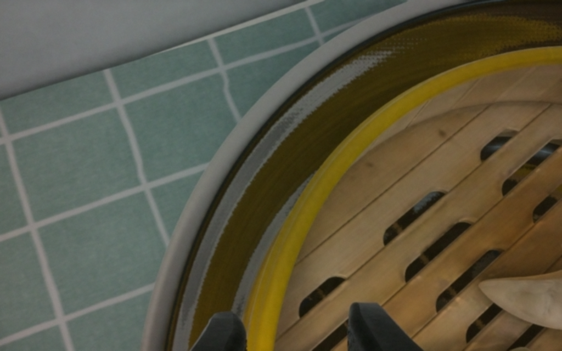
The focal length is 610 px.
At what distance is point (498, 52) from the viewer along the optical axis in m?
0.237

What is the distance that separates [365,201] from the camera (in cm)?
21.2

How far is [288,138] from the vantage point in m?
0.215

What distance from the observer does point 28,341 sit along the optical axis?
0.756 feet

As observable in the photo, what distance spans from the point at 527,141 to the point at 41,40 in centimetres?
19.1

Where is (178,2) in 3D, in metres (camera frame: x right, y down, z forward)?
(-0.043, -0.073, 0.256)

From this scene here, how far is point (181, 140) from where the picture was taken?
0.850 ft

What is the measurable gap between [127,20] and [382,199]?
130mm

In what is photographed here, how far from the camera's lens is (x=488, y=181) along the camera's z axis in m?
0.219

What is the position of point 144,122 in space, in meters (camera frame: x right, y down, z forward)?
(-0.059, -0.023, 0.260)

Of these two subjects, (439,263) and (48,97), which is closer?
(439,263)

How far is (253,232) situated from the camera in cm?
22.4

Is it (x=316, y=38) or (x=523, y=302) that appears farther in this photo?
(x=316, y=38)

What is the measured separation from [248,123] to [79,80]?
11.2 cm

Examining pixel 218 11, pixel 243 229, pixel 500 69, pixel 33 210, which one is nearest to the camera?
pixel 500 69

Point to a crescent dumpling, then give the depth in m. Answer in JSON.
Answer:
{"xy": [538, 307], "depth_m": 0.191}

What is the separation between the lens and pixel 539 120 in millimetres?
228

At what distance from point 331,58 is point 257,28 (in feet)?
0.304
